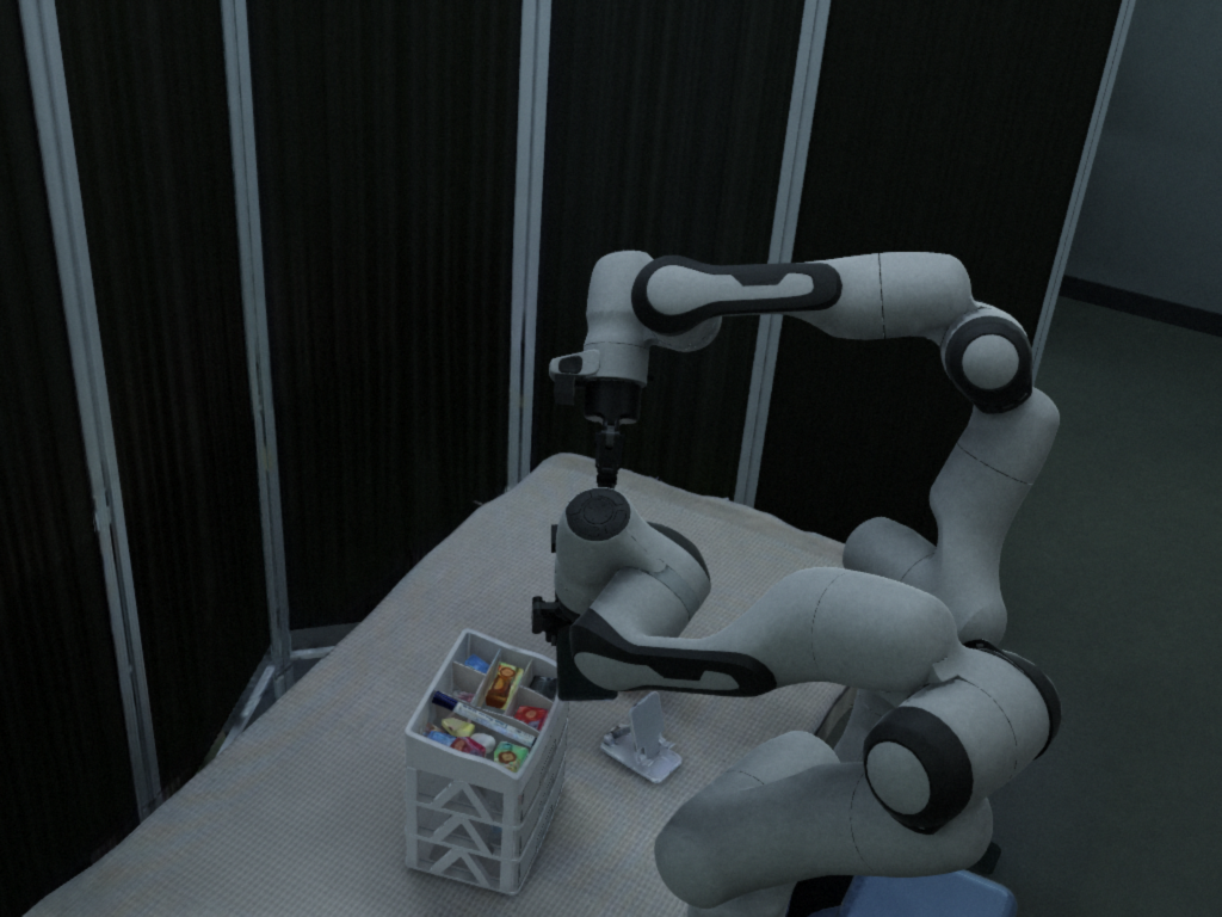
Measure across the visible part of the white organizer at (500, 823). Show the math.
True size ≈ 31.3 cm
Edges: (451, 878), (514, 645)
Apparent size = √((514 - 451)² + (878 - 645)²) = 241 px
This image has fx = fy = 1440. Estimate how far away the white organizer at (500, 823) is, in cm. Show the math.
Depth = focal length · true size / apparent size = 1440 · 31.3 / 241 = 187.0 cm
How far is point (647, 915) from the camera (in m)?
1.854
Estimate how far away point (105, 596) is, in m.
2.383
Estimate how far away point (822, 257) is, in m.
3.025
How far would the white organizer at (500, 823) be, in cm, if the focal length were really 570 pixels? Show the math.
Depth = focal length · true size / apparent size = 570 · 31.3 / 241 = 74.0 cm
